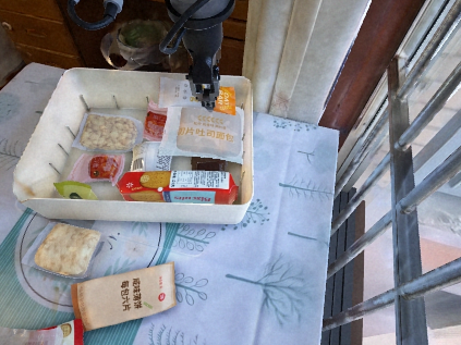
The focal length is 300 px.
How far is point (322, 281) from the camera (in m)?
0.426
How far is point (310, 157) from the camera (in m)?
0.545
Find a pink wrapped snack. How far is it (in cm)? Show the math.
Position in the image: (109, 169)
Edges: (74, 165), (122, 170)
Apparent span = √((122 - 74)² + (170 - 165)²) = 48 px
Physical span ≈ 8.0 cm
Depth = focal length × physical span / apparent span = 300 × 8.0 / 48 = 50.0 cm
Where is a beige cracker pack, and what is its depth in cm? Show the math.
Position in the image: (91, 302)
Edges: (120, 273), (131, 319)
Apparent span = √((131 - 120)² + (319 - 273)²) = 47 px
Physical span ≈ 5.9 cm
Depth = focal length × physical span / apparent span = 300 × 5.9 / 47 = 37.7 cm
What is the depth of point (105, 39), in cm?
134.1
